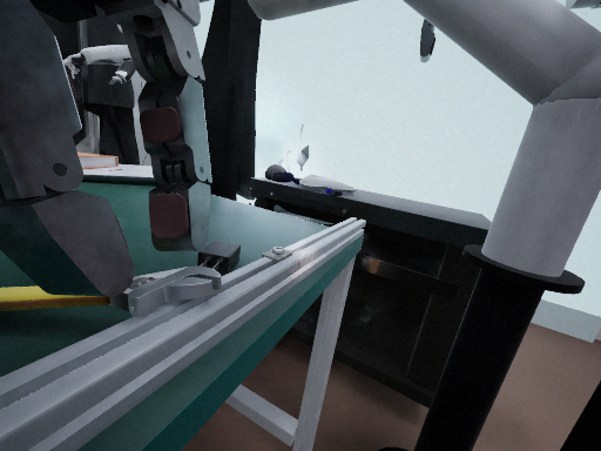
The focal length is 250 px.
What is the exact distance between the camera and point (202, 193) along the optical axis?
0.193m

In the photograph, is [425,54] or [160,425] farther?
[425,54]

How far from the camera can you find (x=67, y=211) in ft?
0.332

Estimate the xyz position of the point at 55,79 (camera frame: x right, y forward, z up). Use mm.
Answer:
(-95, 98, 57)

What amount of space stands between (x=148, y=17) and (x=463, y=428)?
2.646ft

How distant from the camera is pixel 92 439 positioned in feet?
0.357

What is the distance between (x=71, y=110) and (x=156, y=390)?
5.47 inches

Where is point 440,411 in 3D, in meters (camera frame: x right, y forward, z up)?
(0.314, 0.564, -0.417)

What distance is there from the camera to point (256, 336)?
0.184 metres

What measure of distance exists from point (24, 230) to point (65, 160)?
1.20 inches

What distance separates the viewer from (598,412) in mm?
184

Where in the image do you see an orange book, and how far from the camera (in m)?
(95,162), 0.671 m

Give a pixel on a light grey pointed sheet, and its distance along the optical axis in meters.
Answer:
[335,184], 0.999 meters

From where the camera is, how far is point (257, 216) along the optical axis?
1.683 feet

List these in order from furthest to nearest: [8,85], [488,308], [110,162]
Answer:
[110,162], [488,308], [8,85]

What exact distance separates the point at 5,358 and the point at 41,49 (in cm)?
16.0

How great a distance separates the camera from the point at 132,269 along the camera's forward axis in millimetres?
130

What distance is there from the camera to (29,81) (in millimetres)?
90

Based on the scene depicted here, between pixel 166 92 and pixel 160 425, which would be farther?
pixel 166 92
